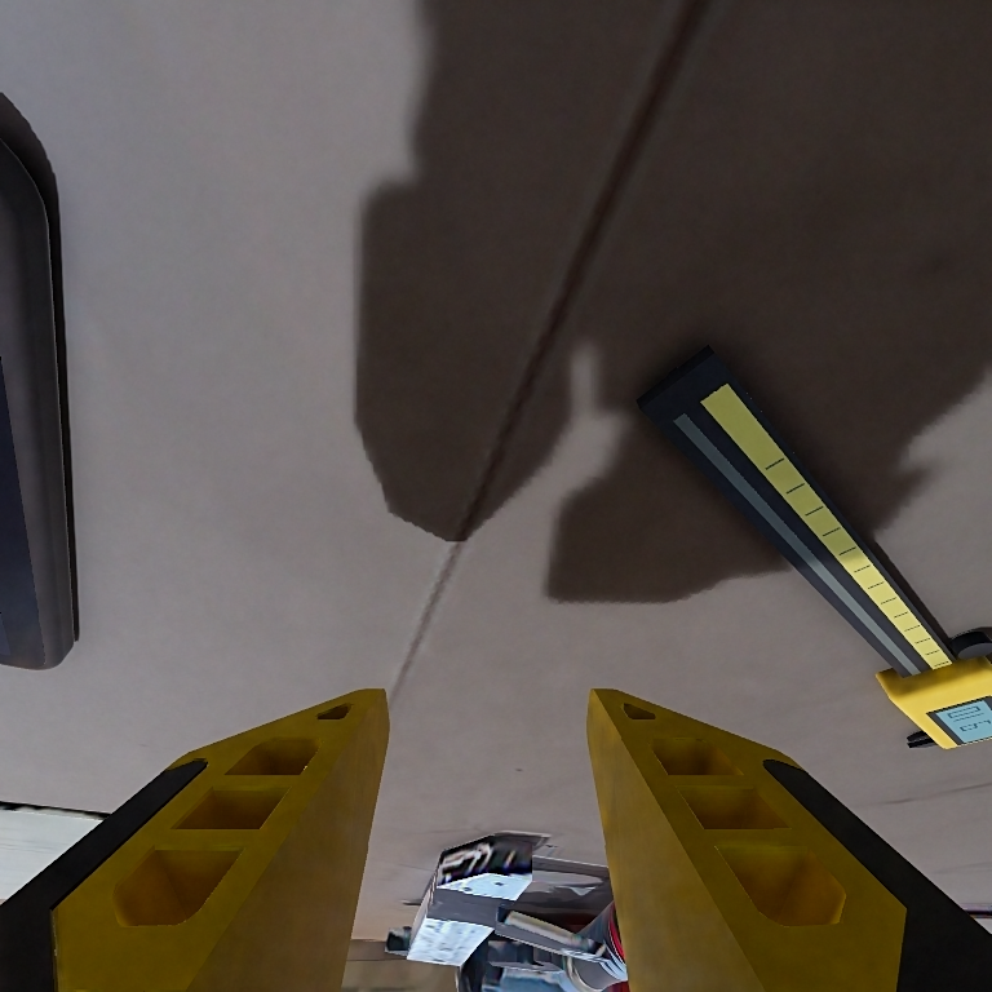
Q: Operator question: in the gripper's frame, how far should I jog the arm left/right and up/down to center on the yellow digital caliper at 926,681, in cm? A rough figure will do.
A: right: 15 cm, then down: 3 cm
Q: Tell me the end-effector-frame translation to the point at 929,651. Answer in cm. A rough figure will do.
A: right: 14 cm, then down: 2 cm, then forward: 4 cm
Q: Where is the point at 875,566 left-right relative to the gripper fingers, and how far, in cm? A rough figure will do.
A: right: 10 cm
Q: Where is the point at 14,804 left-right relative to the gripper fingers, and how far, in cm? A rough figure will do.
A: left: 29 cm
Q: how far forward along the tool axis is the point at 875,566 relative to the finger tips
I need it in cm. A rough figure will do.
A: 3 cm
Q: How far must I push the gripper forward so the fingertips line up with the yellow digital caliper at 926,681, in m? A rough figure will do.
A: 0.04 m
